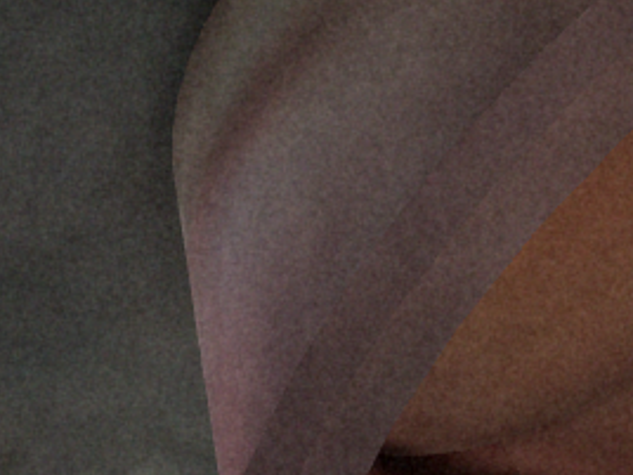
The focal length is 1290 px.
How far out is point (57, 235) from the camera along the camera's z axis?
34.7 cm

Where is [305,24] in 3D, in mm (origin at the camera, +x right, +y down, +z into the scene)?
(-2, -42, 261)

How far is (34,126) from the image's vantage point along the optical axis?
0.327 metres

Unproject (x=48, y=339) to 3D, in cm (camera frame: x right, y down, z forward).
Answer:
(-7.6, 2.9, 36.4)

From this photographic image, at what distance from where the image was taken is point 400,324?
16.0cm

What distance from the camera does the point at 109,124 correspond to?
33.4 centimetres

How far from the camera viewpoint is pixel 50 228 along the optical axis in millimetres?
345

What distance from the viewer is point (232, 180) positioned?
26.0cm

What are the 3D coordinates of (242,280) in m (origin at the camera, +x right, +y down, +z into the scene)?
(-0.014, 0.008, 0.236)

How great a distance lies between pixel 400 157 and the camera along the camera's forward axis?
0.638ft

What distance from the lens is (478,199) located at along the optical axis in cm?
15.5

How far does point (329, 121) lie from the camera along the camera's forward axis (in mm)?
224
